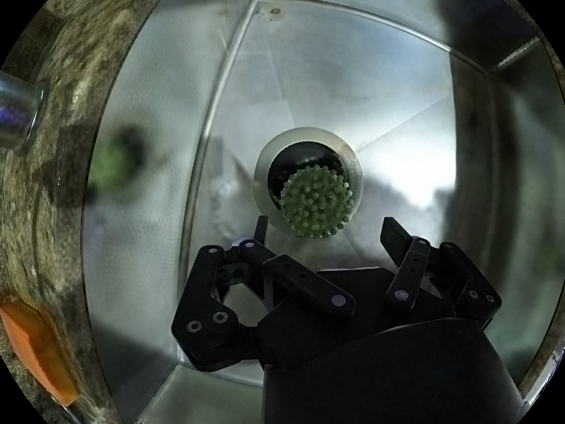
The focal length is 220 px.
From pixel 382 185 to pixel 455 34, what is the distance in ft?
0.872

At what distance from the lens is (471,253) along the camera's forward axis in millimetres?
208

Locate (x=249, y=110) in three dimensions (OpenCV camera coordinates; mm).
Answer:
(-36, -110, 215)

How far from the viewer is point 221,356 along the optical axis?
65 millimetres

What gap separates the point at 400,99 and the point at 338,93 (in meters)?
0.078

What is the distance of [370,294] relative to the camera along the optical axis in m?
0.079

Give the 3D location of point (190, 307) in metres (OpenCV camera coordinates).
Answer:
(-0.034, 0.035, 0.070)

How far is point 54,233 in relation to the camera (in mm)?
64

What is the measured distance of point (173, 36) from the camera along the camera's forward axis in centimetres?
10.9

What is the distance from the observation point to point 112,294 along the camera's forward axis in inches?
4.26

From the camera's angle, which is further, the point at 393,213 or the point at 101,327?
the point at 393,213

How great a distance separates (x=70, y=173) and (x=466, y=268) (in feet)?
0.671

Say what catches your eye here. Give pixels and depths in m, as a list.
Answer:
- green scrubber (304, 208): 0.188 m

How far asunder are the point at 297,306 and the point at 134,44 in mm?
162

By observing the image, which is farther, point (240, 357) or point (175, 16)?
point (175, 16)

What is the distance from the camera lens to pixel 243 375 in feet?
0.730

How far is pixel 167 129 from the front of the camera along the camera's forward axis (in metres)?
0.147

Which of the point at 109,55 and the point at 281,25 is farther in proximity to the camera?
the point at 281,25
